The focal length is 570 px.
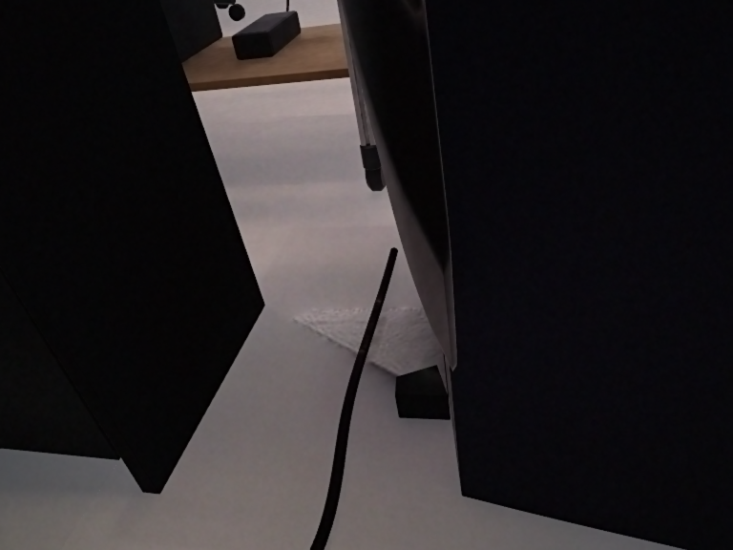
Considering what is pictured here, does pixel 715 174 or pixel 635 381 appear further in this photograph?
pixel 635 381

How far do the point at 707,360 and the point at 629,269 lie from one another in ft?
0.203

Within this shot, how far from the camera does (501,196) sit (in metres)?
0.264

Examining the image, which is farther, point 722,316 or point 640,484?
point 640,484

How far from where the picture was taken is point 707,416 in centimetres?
29.1

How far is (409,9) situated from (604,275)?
179mm

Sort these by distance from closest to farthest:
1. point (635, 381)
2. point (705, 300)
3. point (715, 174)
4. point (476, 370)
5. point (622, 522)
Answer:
point (715, 174) < point (705, 300) < point (635, 381) < point (476, 370) < point (622, 522)

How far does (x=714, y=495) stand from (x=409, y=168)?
0.965 feet

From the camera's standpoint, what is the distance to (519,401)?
0.332 meters

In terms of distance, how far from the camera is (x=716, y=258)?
24.4 centimetres

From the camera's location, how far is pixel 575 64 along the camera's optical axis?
0.728ft

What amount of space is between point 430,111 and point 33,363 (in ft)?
1.141

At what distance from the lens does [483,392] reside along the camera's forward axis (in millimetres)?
339

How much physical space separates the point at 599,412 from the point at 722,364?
6.8 cm

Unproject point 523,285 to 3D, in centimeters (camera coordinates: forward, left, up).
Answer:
(28.7, -7.9, -0.6)

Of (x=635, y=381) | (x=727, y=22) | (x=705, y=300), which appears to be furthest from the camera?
(x=635, y=381)

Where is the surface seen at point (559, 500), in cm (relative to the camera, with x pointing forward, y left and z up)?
(36.8, -12.4, -14.5)

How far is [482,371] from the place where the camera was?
0.330m

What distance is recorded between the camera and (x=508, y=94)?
238mm

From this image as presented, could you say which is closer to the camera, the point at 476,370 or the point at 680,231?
the point at 680,231

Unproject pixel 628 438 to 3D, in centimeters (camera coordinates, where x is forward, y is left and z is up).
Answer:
(31.8, -14.6, -9.1)

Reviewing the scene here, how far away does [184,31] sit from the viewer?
89.0cm
